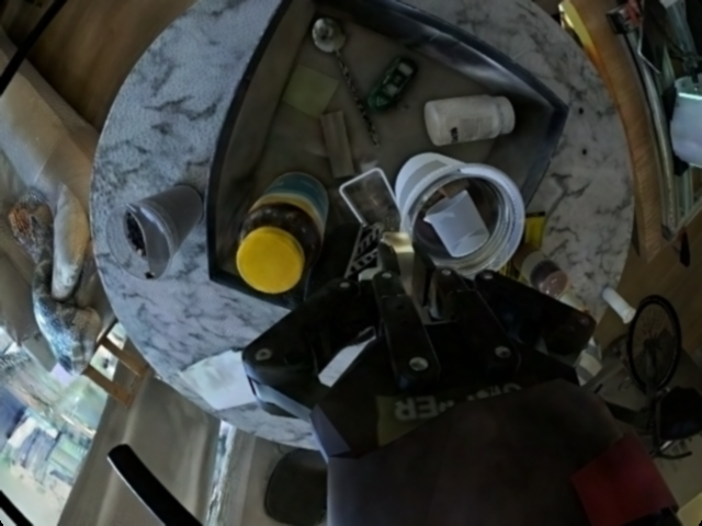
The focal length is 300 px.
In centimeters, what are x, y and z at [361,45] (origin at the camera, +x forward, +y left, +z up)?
(27.5, -1.2, 24.4)

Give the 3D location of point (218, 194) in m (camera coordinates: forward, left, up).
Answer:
(0.271, 0.130, 0.068)

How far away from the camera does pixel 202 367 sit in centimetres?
53.1

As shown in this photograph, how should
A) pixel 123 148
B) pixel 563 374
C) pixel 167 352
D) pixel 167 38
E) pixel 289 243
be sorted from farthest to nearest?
pixel 167 352, pixel 123 148, pixel 167 38, pixel 289 243, pixel 563 374

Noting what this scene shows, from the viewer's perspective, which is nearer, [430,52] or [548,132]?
[548,132]

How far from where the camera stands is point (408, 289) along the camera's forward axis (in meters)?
0.169

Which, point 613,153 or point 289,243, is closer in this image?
point 289,243

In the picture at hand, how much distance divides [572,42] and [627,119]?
19.8 cm

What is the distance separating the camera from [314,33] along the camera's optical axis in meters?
0.258

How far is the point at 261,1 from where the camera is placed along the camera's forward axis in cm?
24.2

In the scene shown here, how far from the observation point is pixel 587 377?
1.352 feet

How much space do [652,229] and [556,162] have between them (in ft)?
1.282

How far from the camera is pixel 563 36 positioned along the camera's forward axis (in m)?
0.248

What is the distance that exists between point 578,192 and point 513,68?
0.892 feet

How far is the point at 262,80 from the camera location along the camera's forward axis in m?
0.238

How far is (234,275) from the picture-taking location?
1.025 feet

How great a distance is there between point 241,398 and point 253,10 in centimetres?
68.3
